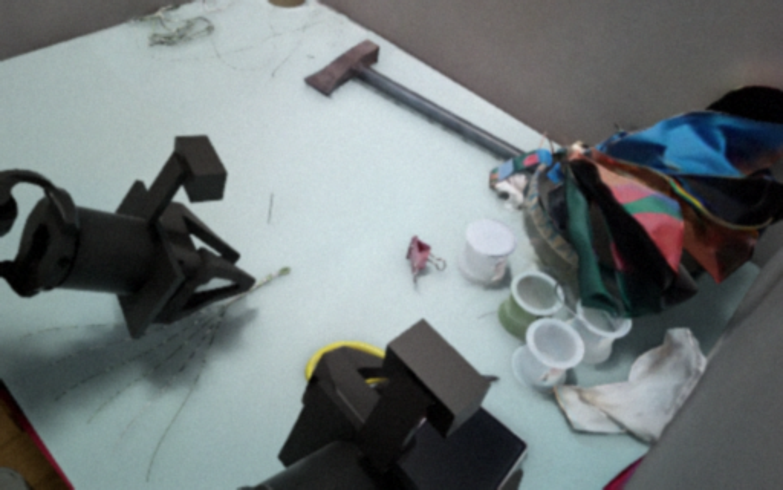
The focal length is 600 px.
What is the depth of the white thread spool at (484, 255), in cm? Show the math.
Actual size ≈ 6.5 cm
Edges: (475, 284), (497, 220)
Size in pixels = √((497 - 475)² + (284 - 220)²) = 68 px
Distance from the camera = focal length · actual size / size in pixels = 600 · 6.5 / 68 = 57.4 cm
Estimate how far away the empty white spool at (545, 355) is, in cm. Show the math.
Actual size ≈ 6.5 cm
Edges: (524, 385), (568, 324)
Size in pixels = √((568 - 524)² + (385 - 324)²) = 75 px
Distance from the camera = focal length · actual size / size in pixels = 600 · 6.5 / 75 = 52.0 cm
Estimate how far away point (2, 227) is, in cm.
34.2
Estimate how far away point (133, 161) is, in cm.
63.0
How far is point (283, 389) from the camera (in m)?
0.49
